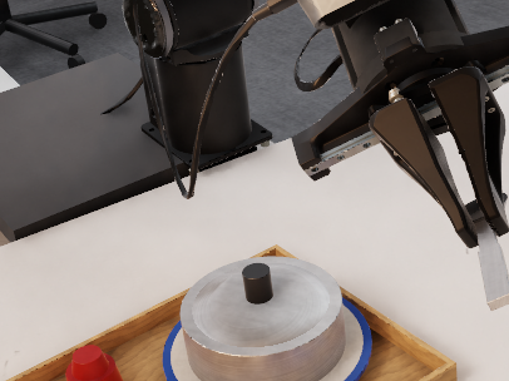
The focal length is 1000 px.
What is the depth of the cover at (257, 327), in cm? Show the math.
Real span ≈ 9.0 cm
Opposite edges: (183, 336), (343, 318)
Span in pixels = √((343 - 183)² + (336 - 318)²) = 161 px
Depth = focal length · real span / span in pixels = 1000 · 9.0 / 161 = 55.9 cm
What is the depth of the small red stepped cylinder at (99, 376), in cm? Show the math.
Real span ≈ 3.2 cm
Opposite edges: (66, 379), (121, 375)
Span in pixels = √((121 - 66)² + (379 - 375)²) = 55 px
Depth = focal length · real span / span in pixels = 1000 · 3.2 / 55 = 58.2 cm
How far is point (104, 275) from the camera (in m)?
0.706
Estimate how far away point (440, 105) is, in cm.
47.0
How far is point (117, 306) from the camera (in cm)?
67.2
